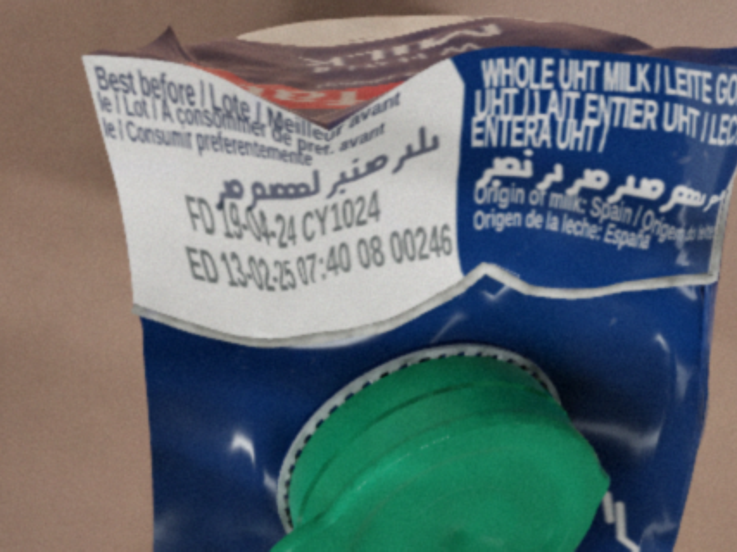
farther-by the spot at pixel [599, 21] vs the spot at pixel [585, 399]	170 mm
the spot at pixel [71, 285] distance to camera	296 mm
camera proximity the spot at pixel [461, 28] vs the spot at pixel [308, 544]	The spot at pixel [308, 544]
